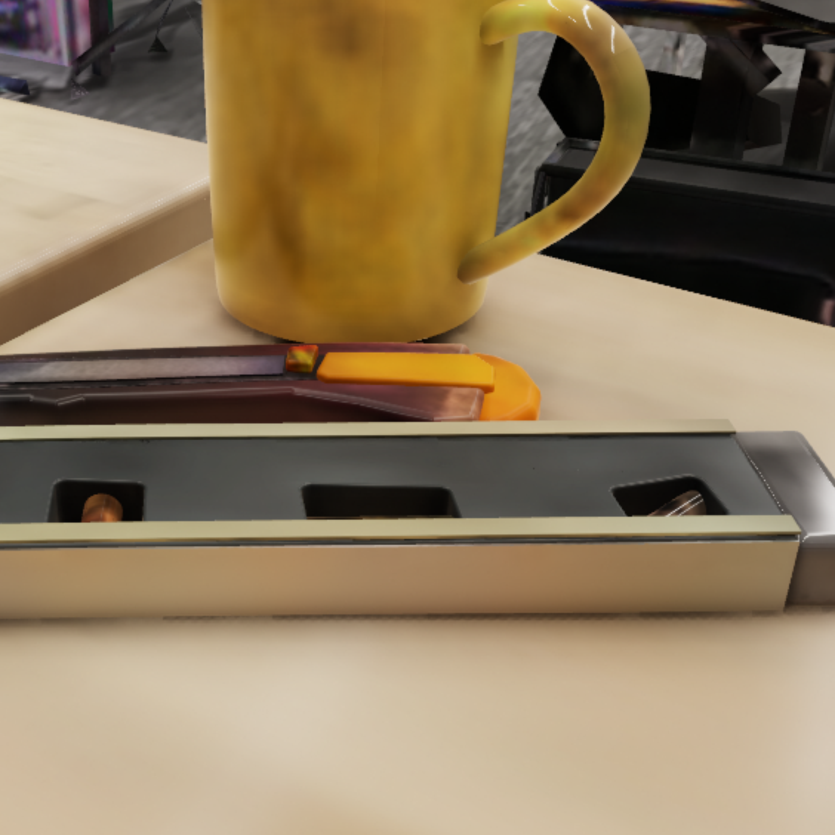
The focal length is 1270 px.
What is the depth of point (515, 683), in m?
0.234
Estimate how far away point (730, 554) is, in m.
0.244
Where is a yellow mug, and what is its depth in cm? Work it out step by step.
Pixel: (412, 28)
Endpoints: (207, 135), (649, 120)
Apparent size = √((649 − 207)² + (135 − 120)²) = 442 px
True size ≈ 11.4 cm
Depth = focal length × true size ÷ apparent size = 1270 × 11.4 ÷ 442 = 32.8 cm
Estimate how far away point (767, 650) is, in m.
0.242
